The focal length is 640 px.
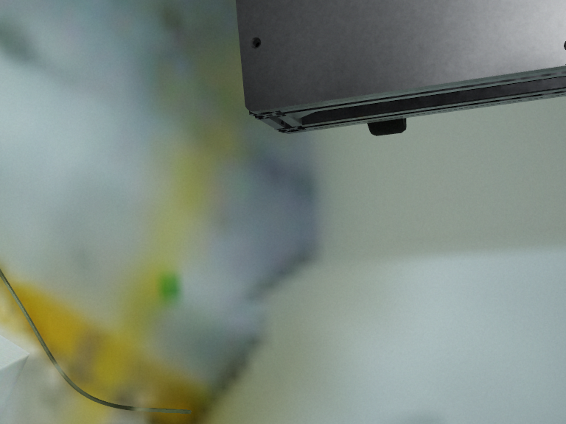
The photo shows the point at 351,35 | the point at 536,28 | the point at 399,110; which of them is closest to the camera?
the point at 536,28

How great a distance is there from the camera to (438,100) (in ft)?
2.010

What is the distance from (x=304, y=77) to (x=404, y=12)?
98 mm

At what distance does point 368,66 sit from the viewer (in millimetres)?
536

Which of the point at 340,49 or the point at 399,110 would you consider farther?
the point at 399,110

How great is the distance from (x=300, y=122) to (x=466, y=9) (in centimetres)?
19.3

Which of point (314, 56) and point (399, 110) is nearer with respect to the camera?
point (314, 56)

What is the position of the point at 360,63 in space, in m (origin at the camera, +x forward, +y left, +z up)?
(0.538, -0.065, 0.125)

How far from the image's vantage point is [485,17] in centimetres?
51.3

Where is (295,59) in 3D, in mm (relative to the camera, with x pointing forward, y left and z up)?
(552, -11, 132)

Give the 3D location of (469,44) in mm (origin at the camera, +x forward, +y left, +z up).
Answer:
(516, -151, 135)

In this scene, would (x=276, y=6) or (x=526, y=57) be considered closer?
(x=526, y=57)

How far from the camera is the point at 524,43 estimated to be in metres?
0.505

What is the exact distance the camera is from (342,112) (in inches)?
25.03

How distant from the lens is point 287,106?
553mm

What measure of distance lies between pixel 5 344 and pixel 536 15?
3.091 ft

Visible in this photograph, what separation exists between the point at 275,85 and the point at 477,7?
0.580 feet

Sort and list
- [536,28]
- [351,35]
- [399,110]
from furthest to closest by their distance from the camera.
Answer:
[399,110] → [351,35] → [536,28]

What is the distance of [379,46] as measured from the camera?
53.4 cm

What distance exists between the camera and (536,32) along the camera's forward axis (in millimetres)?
503

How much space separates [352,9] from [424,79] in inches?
3.37

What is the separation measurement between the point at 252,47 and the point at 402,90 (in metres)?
0.137

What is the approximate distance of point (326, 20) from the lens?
1.792ft
